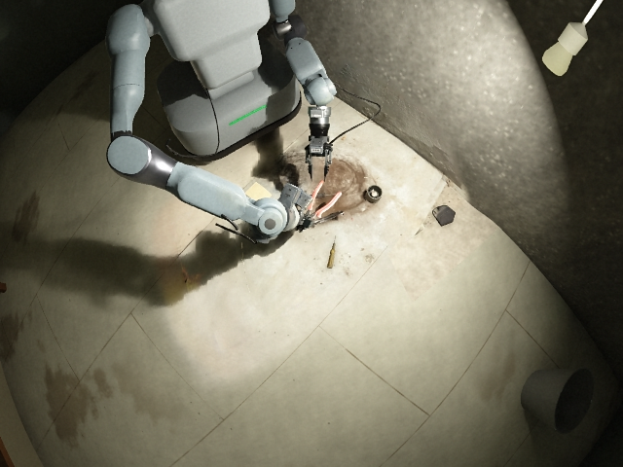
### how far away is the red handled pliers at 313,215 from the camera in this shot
936mm

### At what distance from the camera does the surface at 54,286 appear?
1018mm

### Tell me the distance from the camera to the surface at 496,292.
981mm

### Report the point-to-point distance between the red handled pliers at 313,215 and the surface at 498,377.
1050mm

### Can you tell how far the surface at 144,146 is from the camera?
468mm

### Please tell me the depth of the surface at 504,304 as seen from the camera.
965mm

